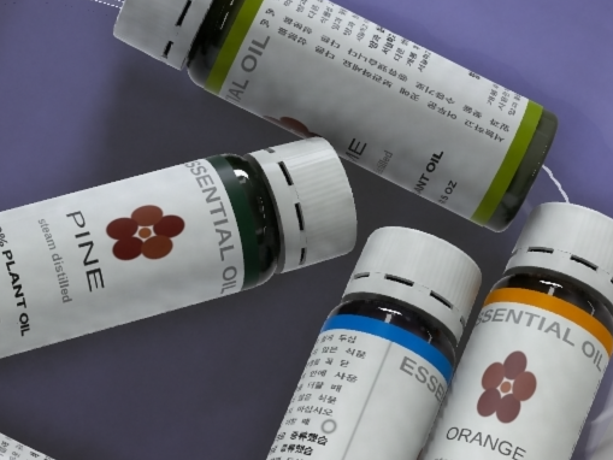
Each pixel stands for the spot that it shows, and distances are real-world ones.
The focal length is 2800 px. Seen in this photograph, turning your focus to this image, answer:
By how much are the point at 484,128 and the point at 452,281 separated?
0.03 metres

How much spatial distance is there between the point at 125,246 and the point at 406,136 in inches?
2.15

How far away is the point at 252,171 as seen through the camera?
1.565 ft

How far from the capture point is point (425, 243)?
1.569 ft

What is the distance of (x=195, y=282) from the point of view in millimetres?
473

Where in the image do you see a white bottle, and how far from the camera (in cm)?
(370, 449), 46.3 cm

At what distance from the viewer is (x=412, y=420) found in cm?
46.8

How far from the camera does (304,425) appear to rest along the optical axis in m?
0.47

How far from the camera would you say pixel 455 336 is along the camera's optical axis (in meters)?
0.48

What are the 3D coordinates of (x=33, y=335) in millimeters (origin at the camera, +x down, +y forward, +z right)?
(18, 466, -45)

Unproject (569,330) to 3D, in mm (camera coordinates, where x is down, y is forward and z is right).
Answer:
(17, 476, 45)

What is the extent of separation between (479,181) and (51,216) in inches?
2.98

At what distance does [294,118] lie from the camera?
490 millimetres

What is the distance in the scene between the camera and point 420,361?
470mm
